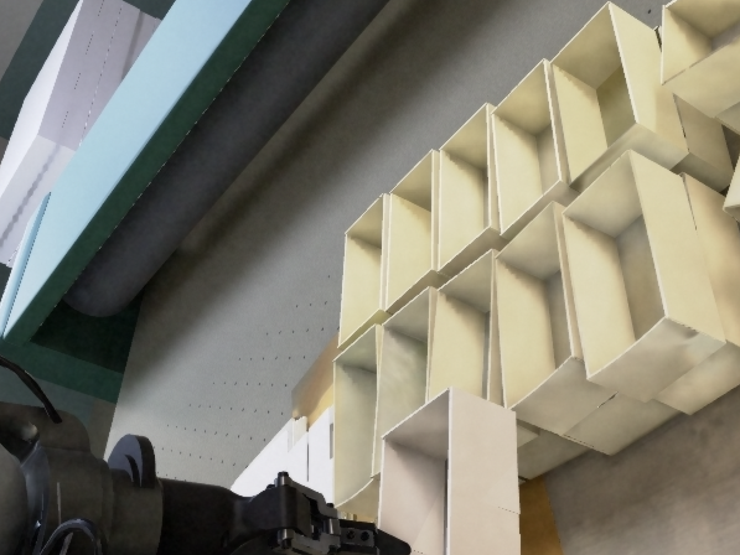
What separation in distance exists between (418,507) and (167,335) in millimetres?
1376

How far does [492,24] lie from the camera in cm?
130.7

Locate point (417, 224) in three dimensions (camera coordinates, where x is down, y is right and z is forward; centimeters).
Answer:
(-5.4, 4.8, 109.9)

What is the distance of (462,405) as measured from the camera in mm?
669

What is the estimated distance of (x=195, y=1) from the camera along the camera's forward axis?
1.733 meters

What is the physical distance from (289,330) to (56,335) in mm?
840

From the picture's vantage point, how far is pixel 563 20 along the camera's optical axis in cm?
115.2

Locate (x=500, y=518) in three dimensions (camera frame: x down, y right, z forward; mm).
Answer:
(144, 78, 639)

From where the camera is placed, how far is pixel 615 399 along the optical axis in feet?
2.466

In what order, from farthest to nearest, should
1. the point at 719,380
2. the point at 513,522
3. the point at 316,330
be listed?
the point at 316,330
the point at 719,380
the point at 513,522

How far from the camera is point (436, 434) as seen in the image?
716mm

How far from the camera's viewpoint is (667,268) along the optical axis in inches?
26.86

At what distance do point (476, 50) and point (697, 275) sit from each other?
26.97 inches

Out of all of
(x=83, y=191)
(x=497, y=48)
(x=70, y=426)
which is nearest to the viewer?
(x=70, y=426)

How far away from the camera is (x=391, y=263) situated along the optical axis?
104.6cm

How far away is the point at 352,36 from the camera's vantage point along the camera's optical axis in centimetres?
162.6

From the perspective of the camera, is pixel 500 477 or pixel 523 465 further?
pixel 523 465

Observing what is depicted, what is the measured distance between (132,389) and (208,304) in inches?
12.76

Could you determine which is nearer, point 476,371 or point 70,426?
point 70,426

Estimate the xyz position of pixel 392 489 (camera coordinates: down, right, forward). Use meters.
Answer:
(0.139, 0.015, 0.705)

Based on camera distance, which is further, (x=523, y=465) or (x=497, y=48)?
(x=497, y=48)

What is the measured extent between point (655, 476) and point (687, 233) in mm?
178

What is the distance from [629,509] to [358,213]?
749 mm
